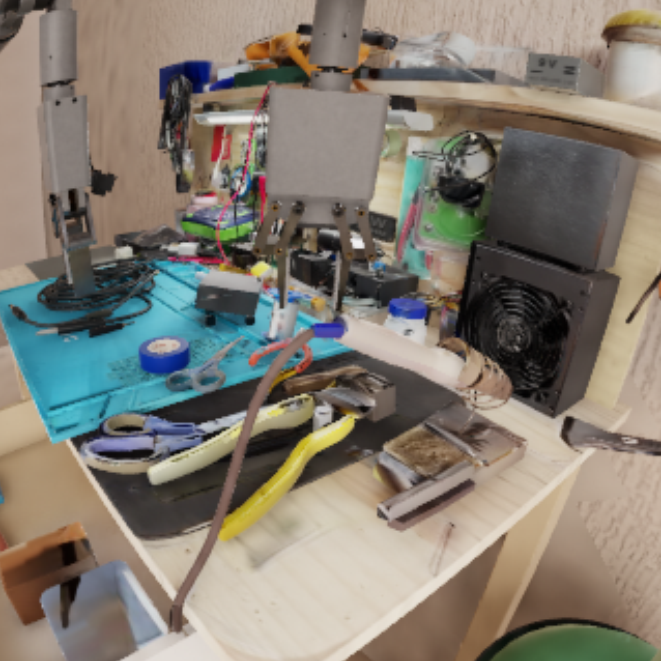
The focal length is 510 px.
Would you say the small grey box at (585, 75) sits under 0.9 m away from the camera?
yes

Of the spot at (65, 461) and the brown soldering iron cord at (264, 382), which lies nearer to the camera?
brown soldering iron cord at (264, 382)

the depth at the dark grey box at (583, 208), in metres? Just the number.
0.436

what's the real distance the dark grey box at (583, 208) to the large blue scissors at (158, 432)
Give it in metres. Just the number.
0.427

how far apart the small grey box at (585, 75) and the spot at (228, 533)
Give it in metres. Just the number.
0.478

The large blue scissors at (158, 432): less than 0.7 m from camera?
yes

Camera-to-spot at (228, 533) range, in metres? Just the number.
0.306

